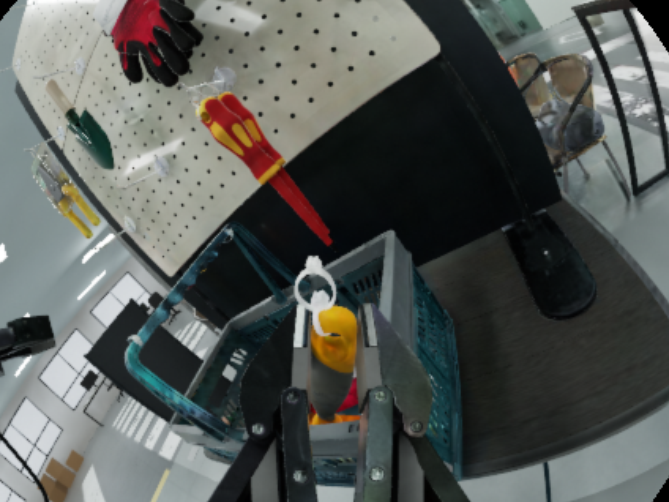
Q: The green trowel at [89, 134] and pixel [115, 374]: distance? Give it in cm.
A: approx. 162.4 centimetres
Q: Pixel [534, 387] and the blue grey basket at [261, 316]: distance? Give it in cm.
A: approx. 34.5 centimetres
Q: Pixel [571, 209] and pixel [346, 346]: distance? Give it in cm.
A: approx. 39.3 centimetres
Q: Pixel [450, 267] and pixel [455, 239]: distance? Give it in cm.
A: approx. 4.5 centimetres
